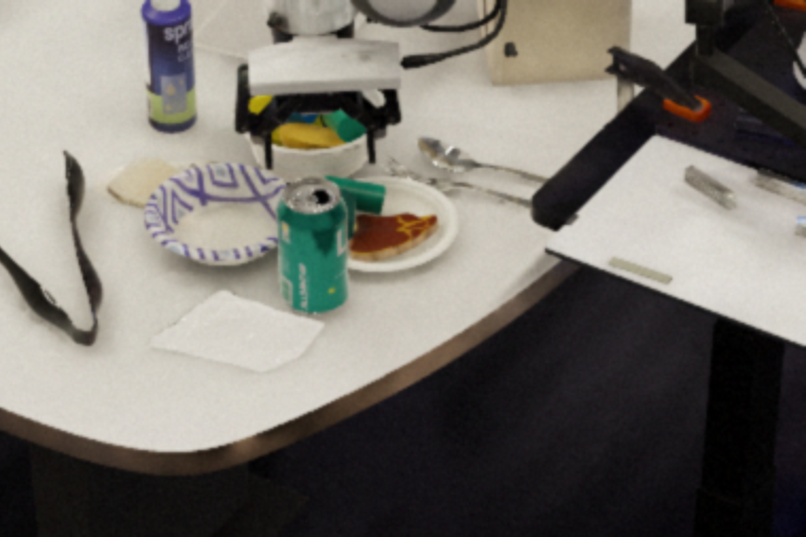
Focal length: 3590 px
The actual length of the green soda can is close to thirteen centimetres.
The camera sees the spray bottle at a depth of three hundred fifty-five centimetres.
The white board seen at (x=768, y=272) and the toy steak seen at (x=384, y=238) are forty-three centimetres apart.
